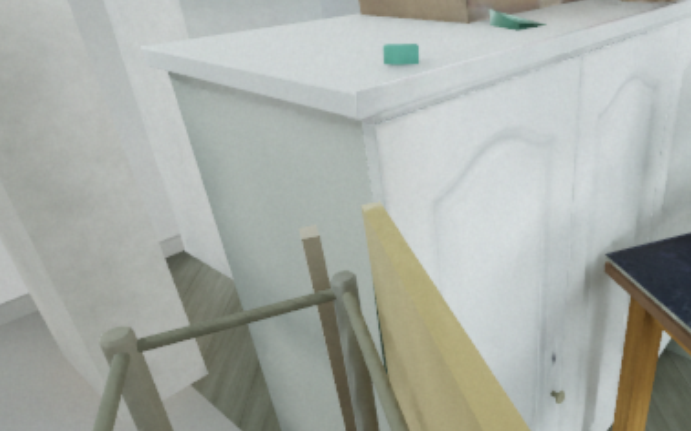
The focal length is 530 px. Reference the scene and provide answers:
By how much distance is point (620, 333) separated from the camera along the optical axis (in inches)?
44.85

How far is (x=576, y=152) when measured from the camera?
0.752 meters

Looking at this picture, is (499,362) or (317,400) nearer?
(499,362)

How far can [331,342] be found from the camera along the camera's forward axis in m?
0.553

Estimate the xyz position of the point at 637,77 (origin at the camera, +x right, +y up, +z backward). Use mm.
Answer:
(508, 245, -837)

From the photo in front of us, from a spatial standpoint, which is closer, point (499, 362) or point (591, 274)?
point (499, 362)

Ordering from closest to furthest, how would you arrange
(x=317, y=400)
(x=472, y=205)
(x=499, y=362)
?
(x=472, y=205), (x=499, y=362), (x=317, y=400)

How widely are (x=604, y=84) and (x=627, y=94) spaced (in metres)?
0.103

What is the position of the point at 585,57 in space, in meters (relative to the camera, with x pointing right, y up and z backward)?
(0.340, 0.226, -0.696)

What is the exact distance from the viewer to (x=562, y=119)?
69.8 centimetres

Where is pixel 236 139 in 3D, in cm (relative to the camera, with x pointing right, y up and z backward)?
(-12.1, 9.2, -71.2)

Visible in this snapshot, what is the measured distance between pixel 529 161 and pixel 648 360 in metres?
0.557

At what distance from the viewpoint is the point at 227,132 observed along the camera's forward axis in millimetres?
724

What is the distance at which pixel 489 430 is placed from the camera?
0.650ft

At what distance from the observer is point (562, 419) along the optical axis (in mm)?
1020

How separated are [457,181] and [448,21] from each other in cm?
30.8

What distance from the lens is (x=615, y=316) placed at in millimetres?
1079

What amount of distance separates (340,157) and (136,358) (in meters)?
0.248

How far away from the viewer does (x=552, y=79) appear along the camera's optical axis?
0.657m

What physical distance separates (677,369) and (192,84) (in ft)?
5.281

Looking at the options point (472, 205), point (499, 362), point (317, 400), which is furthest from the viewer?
point (317, 400)

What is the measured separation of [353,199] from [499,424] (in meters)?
0.380
